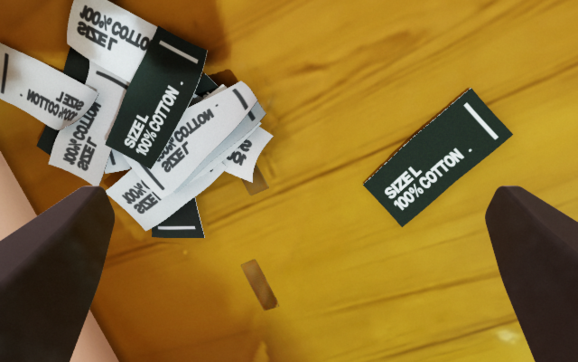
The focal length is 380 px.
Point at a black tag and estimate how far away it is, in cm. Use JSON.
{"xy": [400, 178], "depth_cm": 25.5}
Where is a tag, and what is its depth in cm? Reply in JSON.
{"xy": [59, 103], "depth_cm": 28.2}
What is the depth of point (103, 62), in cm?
26.3
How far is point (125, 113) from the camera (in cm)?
26.1
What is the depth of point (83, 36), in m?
0.261
